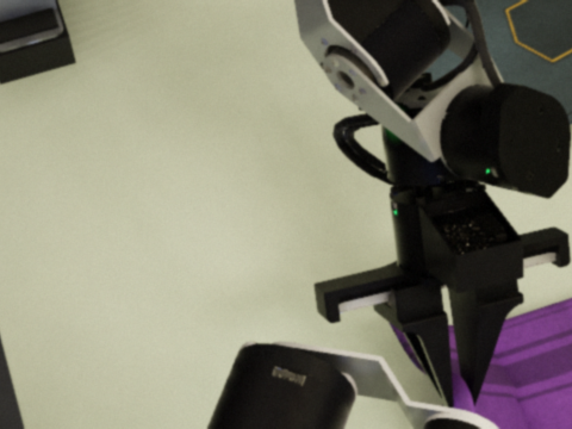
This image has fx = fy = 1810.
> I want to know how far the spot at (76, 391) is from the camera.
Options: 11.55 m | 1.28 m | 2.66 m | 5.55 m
1.28 m
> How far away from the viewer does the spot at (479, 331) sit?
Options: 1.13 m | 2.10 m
1.13 m
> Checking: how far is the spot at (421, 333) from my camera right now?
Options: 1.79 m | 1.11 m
1.11 m
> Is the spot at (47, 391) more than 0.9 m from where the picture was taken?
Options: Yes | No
Yes
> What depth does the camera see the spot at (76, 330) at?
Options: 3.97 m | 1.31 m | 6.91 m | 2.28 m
1.31 m
